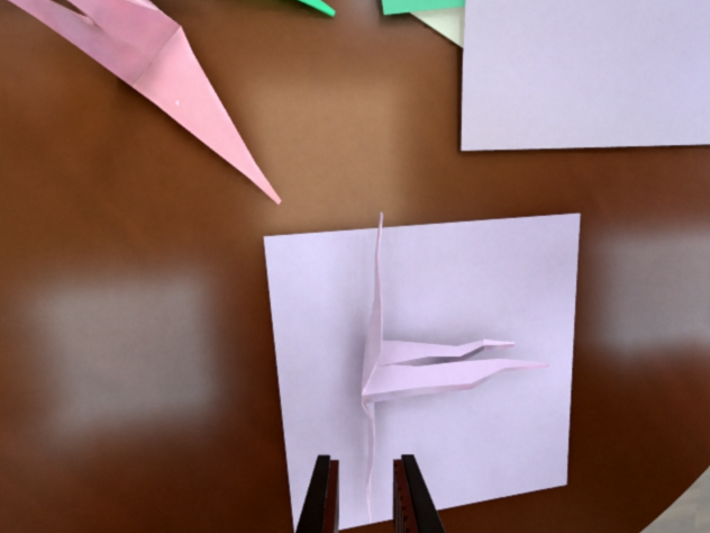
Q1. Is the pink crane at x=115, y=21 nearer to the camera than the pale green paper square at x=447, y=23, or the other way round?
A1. the pink crane

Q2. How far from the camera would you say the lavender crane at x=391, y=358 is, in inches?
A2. 6.0 inches

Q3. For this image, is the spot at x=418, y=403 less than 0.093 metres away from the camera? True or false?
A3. false

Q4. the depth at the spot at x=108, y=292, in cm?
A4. 14.4 centimetres

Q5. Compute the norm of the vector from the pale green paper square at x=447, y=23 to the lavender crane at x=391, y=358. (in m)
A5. 0.138 metres

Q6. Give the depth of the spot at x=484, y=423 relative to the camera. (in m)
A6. 0.182 metres

